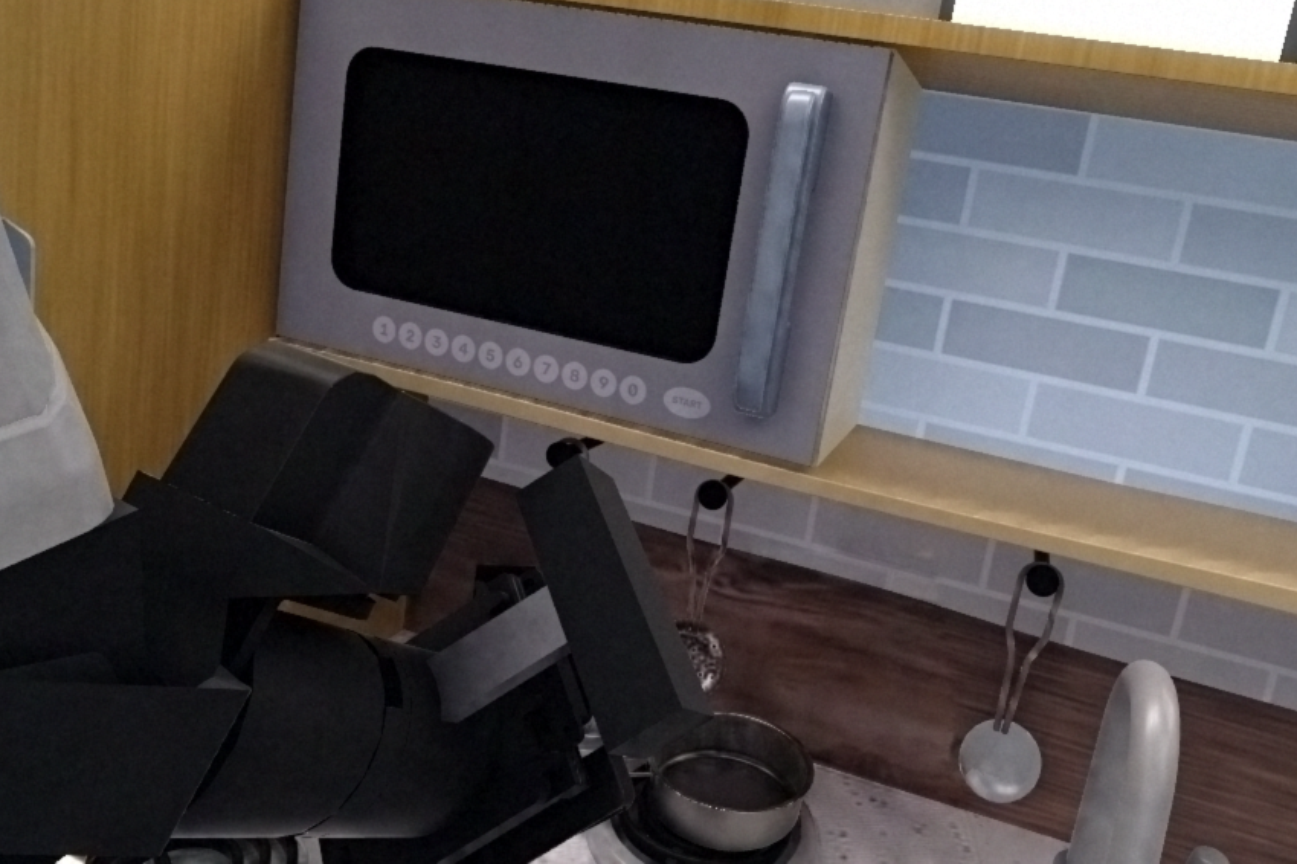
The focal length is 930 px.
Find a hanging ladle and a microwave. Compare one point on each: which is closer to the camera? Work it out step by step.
Hanging ladle: pixel (997, 757), depth ≈ 54.9 cm
Microwave: pixel (569, 199), depth ≈ 46.6 cm
Comparison: 46.6 < 54.9
Answer: microwave
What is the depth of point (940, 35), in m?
0.40
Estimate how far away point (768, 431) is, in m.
0.45
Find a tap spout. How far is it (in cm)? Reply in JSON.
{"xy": [1143, 731], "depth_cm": 37.1}
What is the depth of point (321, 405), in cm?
22.6
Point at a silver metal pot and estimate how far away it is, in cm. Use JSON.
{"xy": [708, 793], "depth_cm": 54.6}
